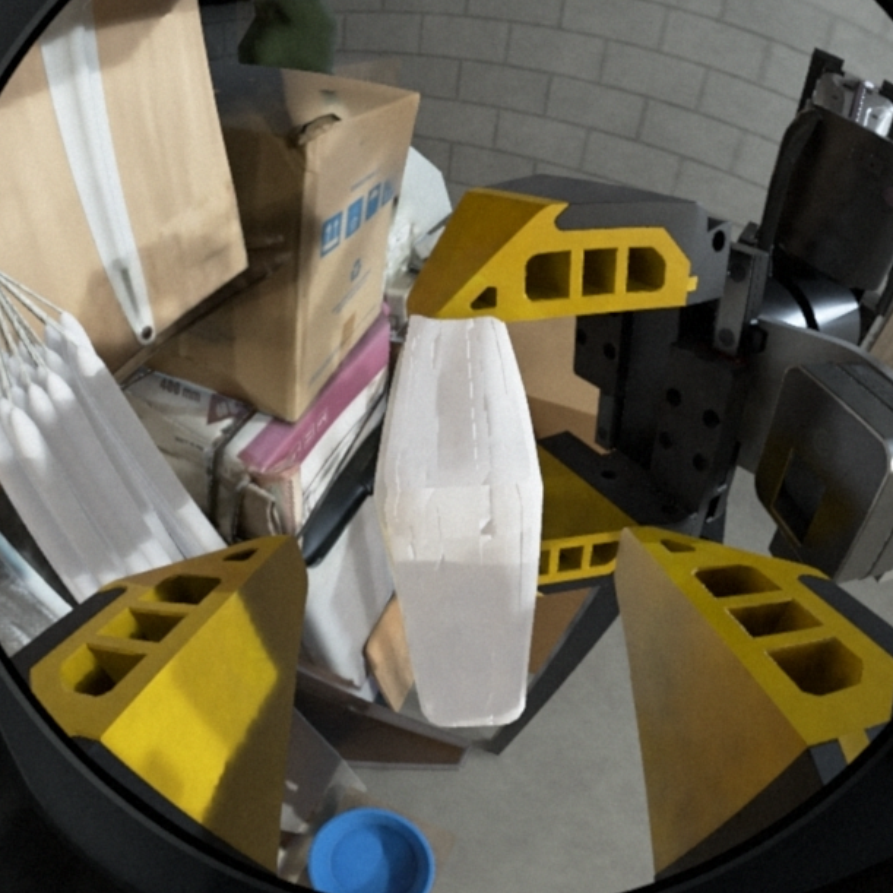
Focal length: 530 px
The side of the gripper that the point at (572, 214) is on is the right.
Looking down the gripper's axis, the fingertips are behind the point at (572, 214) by 3.9 centimeters.
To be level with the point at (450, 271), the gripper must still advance 4.3 centimeters.
